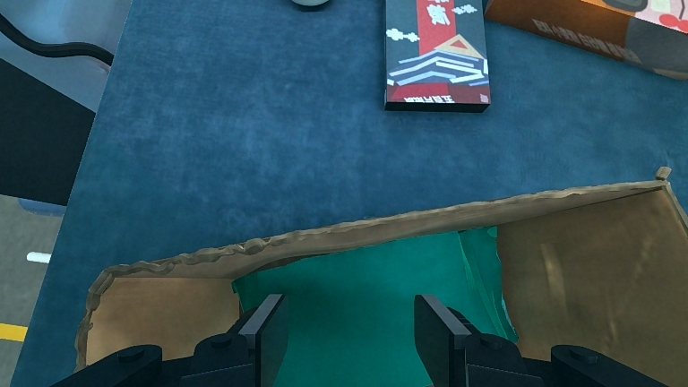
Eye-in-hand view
- Calculate the end-effector-frame translation, excluding approach, that aligns the gripper with the spot at pixel (636, 69). (in centimeters)
- right by 29.0 cm; up by 17.6 cm
- Sideways and up-down adjustment to point the claw at the spot at pixel (640, 367) (centimeters)?
- right by 13.4 cm; down by 3.0 cm
- Test item: indicate whether the spot at pixel (503, 287) is located left or right of the gripper.
- right
- Tool tip moves 7 cm along its heading. Still short of the spot at pixel (503, 287) afterwards? (Y/N)
- Y
